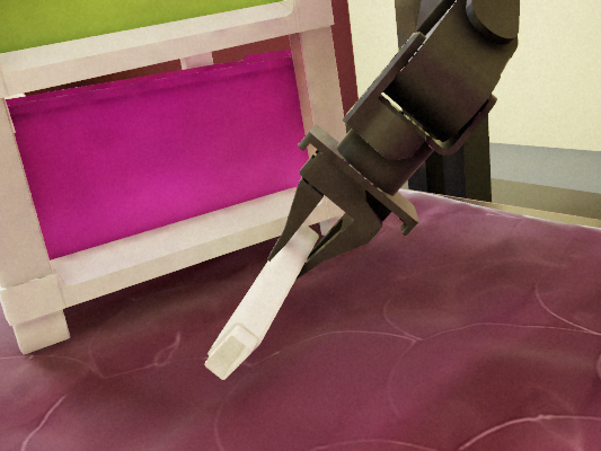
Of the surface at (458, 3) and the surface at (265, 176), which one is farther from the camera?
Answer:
The surface at (265, 176).
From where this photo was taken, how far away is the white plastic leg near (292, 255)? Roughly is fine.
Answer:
48 cm.
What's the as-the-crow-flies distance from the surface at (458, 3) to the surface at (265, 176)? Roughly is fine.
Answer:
25 cm.
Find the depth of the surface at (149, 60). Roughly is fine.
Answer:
51 cm.
